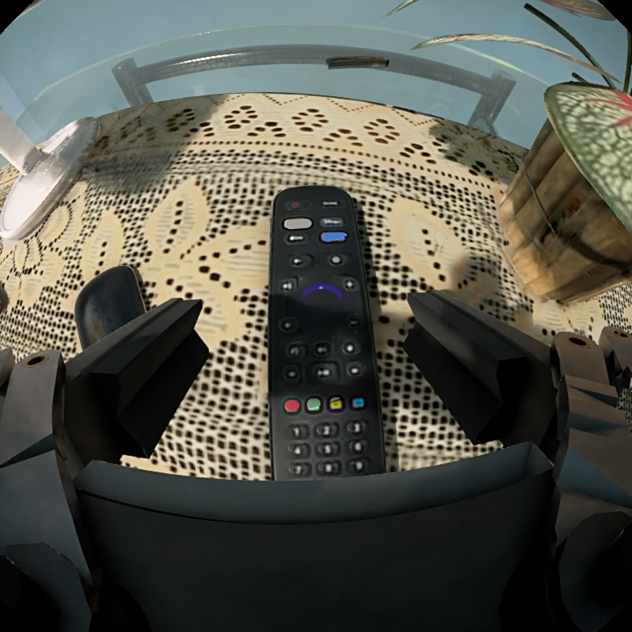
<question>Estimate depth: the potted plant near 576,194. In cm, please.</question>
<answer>9.7cm, roughly.</answer>
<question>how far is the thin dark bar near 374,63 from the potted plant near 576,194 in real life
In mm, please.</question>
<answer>My estimate is 263mm.</answer>
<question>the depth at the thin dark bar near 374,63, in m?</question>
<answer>I'd estimate 0.231m.</answer>
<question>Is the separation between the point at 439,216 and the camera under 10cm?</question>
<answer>no</answer>
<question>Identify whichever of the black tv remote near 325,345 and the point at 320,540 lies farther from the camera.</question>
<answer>Probably the black tv remote near 325,345.</answer>
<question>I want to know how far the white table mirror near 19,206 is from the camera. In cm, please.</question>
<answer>Depth: 16.7cm.</answer>
